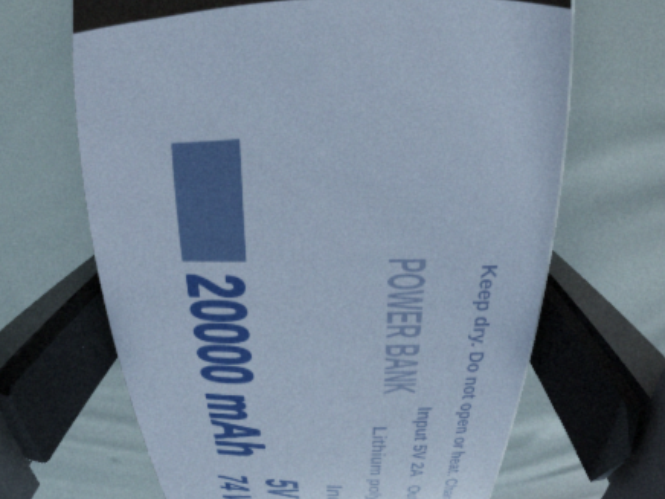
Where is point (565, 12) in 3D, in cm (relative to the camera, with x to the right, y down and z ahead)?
(2.6, -2.7, 4.3)

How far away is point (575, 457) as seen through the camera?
0.138 meters

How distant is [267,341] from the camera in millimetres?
61

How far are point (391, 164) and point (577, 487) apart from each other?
0.166 m

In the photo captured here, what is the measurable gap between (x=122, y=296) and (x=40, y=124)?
0.074 metres

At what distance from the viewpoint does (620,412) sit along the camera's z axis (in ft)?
0.125

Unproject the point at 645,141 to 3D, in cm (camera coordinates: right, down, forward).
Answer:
(7.9, -2.7, 9.5)

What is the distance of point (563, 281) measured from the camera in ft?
0.201

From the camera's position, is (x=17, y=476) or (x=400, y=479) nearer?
(x=17, y=476)

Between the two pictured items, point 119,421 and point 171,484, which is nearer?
point 171,484

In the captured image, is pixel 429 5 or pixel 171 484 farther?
pixel 171 484

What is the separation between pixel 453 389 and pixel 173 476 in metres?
0.053

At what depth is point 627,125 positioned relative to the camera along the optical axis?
0.308 ft

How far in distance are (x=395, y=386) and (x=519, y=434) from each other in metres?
0.096

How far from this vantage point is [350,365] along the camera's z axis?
6.2 cm

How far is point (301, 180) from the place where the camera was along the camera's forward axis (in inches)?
2.06

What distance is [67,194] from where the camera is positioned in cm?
10.8
